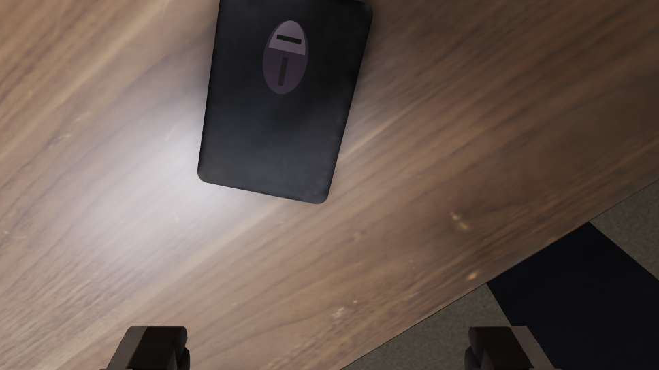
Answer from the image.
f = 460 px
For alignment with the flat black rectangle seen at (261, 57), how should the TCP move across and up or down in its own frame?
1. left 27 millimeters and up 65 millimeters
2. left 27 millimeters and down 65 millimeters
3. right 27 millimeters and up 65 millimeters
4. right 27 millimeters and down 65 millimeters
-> 1
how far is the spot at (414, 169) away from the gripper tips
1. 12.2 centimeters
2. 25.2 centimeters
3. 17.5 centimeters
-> 1
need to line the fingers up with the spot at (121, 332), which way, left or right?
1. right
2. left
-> 2
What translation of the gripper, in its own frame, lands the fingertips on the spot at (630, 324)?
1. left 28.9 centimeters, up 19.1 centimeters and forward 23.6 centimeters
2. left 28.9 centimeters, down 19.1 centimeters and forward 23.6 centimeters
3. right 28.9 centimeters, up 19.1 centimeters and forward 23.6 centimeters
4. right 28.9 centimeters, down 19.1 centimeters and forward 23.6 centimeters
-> 4
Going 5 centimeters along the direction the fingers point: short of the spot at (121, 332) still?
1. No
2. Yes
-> 2
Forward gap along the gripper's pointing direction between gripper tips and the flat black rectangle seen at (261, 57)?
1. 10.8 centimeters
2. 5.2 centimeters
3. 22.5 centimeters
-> 1
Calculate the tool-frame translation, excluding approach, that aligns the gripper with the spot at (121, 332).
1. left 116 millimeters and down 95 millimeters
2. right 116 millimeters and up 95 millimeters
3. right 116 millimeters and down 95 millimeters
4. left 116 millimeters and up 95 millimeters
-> 1
